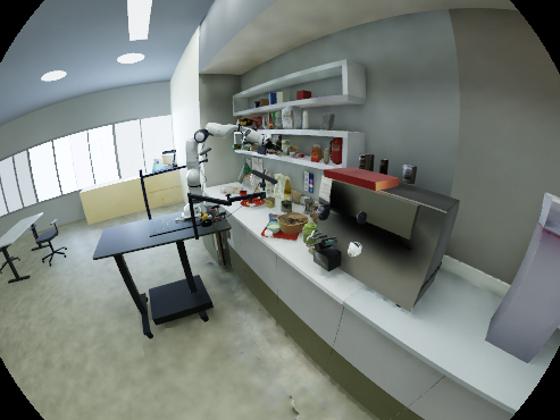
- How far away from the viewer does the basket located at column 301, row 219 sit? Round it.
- It's about 1.7 m away.
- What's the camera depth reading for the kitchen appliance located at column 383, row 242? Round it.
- Close to 0.8 m.
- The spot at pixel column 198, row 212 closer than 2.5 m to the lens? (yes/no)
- Yes.
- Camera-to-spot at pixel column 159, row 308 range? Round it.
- Close to 1.7 m.
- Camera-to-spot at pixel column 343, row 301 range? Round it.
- 0.9 m.
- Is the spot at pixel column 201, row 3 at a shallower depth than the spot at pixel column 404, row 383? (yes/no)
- No.
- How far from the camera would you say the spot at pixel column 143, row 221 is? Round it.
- Approximately 1.7 m.
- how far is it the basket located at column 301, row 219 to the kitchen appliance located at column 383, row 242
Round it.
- They're about 0.9 m apart.
